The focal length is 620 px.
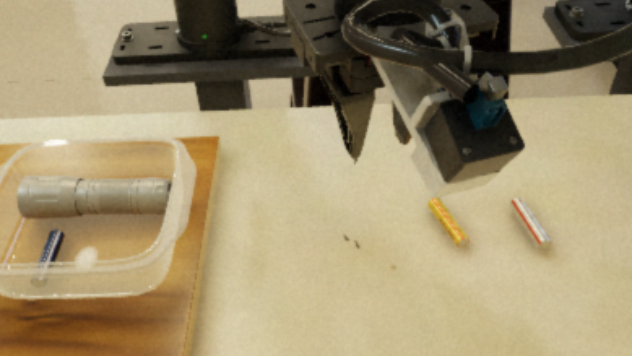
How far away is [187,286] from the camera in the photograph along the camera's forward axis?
0.403 metres

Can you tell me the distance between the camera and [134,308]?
0.392m

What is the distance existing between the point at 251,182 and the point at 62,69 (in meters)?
1.154

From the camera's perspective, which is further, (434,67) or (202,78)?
(202,78)

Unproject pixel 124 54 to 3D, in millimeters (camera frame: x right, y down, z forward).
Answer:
(-195, -125, 614)

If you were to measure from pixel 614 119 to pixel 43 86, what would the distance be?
1.261m

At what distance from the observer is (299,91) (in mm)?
1078

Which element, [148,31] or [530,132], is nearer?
[530,132]

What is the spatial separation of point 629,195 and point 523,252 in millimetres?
105

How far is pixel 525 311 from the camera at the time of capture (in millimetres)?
404

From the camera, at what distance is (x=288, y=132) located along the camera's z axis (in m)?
0.547

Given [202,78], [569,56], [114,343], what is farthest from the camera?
[202,78]

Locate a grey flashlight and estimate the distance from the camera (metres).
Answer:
[138, 199], 0.430 metres

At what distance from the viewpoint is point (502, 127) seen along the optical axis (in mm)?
266

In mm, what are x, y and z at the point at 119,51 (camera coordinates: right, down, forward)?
(-202, -130, 619)

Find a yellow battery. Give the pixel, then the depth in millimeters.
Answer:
[460, 238], 437 millimeters

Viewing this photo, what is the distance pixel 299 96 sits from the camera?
3.502 feet

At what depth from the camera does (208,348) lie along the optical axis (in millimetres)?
388

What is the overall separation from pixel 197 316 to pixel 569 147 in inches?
13.02
